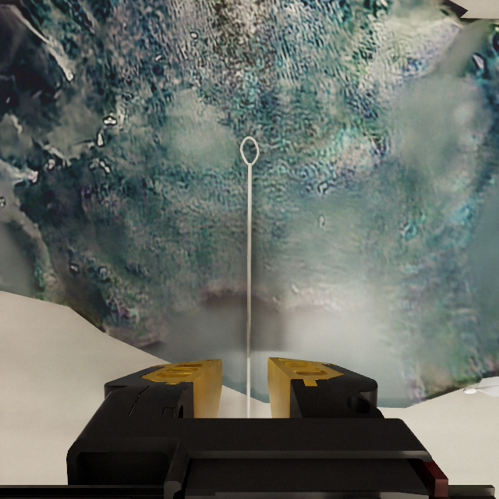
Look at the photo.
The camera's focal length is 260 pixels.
Q: Would the jaws have to travel up or down in the wrist-cam image to be aimed directly at pixel column 81, row 175?
A: Up.
Q: How far are the gripper fingertips from pixel column 115, row 30 (meters)? No need to be exact.
A: The fingertips are 0.19 metres from pixel column 115, row 30.
Q: By how much should the gripper move forward to bring its tips level with pixel column 241, row 294 (meters)? No need to be exact.
A: 0.02 metres ahead.
Q: Looking at the image, how far left or right of the fingertips is pixel column 81, row 175 (meters)? No need to be exact.
A: It's 0.09 metres left.
